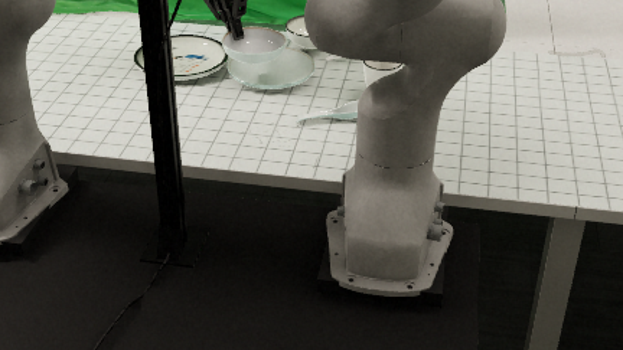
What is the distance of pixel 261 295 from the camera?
1.200 m

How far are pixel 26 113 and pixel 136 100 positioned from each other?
0.362m

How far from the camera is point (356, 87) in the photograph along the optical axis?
168.8 centimetres

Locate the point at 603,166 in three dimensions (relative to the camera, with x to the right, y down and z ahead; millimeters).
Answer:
(493, -15, 1464)

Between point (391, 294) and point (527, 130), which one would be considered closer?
point (391, 294)

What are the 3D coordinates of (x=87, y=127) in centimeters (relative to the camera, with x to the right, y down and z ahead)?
(-40.0, -8.5, 155.2)

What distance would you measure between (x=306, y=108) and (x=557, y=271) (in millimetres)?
533

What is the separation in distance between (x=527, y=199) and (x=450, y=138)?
0.206 m

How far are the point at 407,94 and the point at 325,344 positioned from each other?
1.115 feet

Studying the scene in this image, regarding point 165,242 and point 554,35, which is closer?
point 165,242

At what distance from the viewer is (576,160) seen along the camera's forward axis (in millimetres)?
1478

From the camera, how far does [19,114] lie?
127.4cm

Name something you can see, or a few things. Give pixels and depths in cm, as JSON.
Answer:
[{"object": "light blue white bowl", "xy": [267, 51], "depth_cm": 168.4}, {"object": "plain pale spoon", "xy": [345, 114], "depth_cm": 156.7}]

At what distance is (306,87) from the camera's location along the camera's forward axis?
168.6 cm

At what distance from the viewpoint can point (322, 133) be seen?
154.4 cm

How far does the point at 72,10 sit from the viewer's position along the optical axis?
1.955 m

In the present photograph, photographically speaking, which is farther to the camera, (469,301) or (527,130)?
(527,130)

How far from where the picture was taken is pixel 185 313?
46.09 inches
